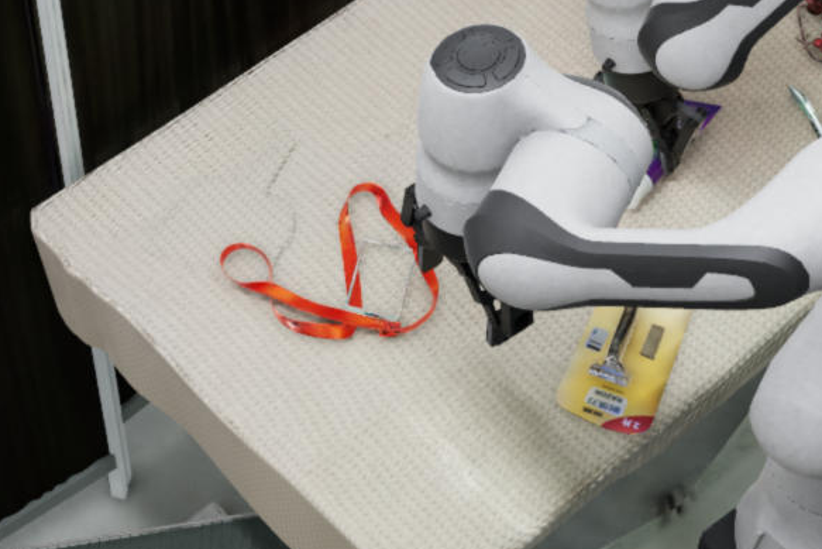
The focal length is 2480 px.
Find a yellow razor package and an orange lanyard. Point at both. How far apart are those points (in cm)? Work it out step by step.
Yellow razor package: pixel (604, 359), depth ≈ 241.0 cm
Orange lanyard: pixel (387, 270), depth ≈ 247.4 cm
Difference in the image plane ≈ 23.0 cm
Depth difference = 247.4 − 241.0 = 6.4 cm
Distance = √(difference in the image plane² + depth difference²) = √(23.0² + 6.4²) = 23.9 cm
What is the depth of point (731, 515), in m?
2.315
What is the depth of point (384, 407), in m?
2.390
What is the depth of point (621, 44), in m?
2.375
